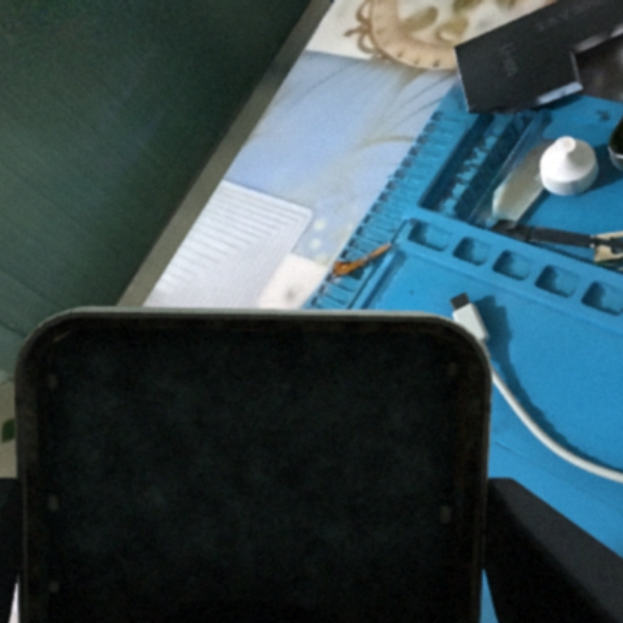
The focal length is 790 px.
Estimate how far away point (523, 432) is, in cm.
28.6
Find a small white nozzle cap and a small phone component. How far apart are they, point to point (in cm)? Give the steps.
Small white nozzle cap: at (570, 168), depth ≈ 30.1 cm
Small phone component: at (604, 245), depth ≈ 29.3 cm
Difference in the image plane ≈ 3.1 cm
Depth difference = 30.1 - 29.3 = 0.8 cm
Total distance = √(difference in the image plane² + depth difference²) = √(3.1² + 0.8²) = 3.2 cm
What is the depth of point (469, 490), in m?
0.121
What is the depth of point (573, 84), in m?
0.315
